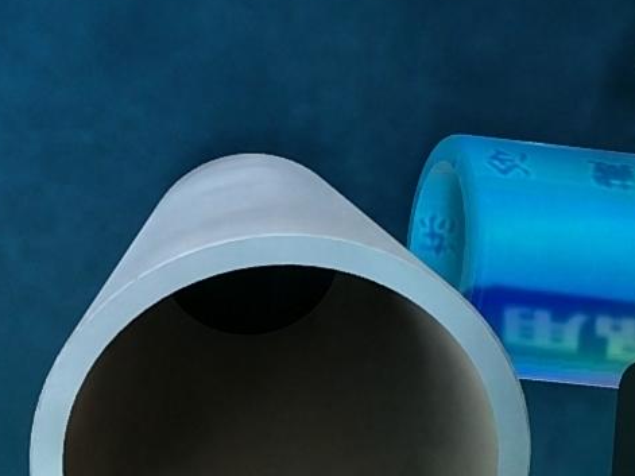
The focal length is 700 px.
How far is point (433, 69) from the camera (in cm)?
15.6
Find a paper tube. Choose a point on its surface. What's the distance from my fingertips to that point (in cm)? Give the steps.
Where the fingertips would meet: at (238, 440), depth ≈ 7.4 cm
Paper tube: at (167, 442), depth ≈ 10.3 cm
Ahead = object depth − fingertip depth = 10.3 − 7.4 = 2.9 cm
Right of the fingertips ≈ -1.0 cm
Down from the fingertips ≈ 1.0 cm
Total distance = √(ahead² + right² + down²) = √(2.9² + (-1.0)² + 1.0²) = 3.2 cm
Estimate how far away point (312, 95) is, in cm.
15.7
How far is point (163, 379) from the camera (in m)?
0.121
